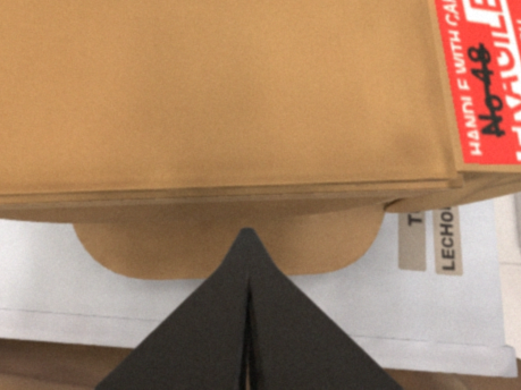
<question>From the fingertips, how far forward (along the gripper axis) is the spot at pixel (x=467, y=9)? Give it in meters. Roughly is fine.</question>
<answer>Roughly 0.05 m</answer>
<question>Vertical offset of the spot at pixel (x=482, y=90) w.r.t. gripper axis, end-effector frame. Give it in meters. Roughly is fine.</question>
<answer>0.05 m up</answer>
<question>What left-right and up-down translation of the end effector aligns it with the spot at pixel (x=442, y=291), leaving depth alone? Give it in meters. Roughly is fine.</question>
<answer>0.15 m to the right and 0.11 m down</answer>
